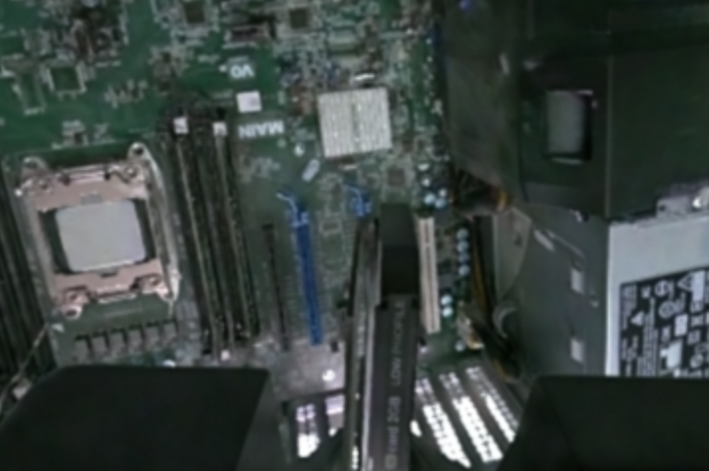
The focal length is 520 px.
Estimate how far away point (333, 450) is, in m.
0.111
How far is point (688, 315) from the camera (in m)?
0.237
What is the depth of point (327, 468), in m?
0.097
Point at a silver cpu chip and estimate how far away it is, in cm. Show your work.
Location: (107, 246)
Edge pixels: (93, 194), (112, 272)
Span in the image = √((112 − 93)² + (272 − 194)²) = 80 px
True span ≈ 4.9 cm
Distance = focal length × true span / span in the image = 520 × 4.9 / 80 = 31.9 cm
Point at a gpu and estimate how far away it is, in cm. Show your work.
Location: (385, 448)
Edge pixels: (345, 344), (417, 344)
Span in the image = 417 − 345 = 72 px
True span ≈ 1.5 cm
Distance = focal length × true span / span in the image = 520 × 1.5 / 72 = 10.8 cm
